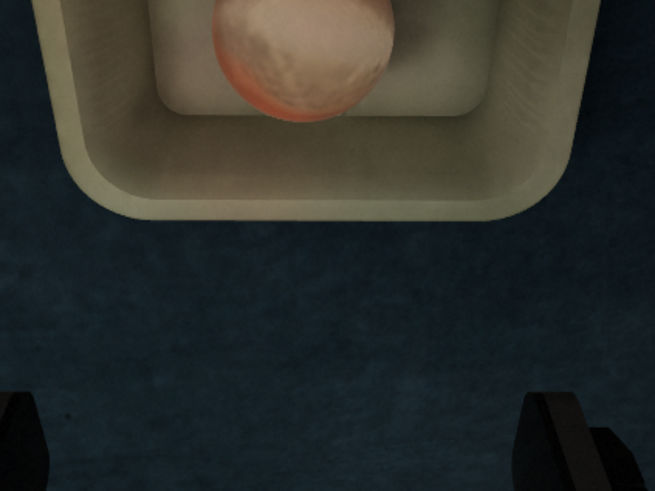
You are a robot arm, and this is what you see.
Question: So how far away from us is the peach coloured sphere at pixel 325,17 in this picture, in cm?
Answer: 24.8 centimetres

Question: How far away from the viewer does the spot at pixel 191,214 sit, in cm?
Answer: 31.0 centimetres

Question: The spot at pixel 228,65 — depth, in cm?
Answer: 26.5 centimetres

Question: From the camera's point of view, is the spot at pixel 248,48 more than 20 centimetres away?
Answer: yes

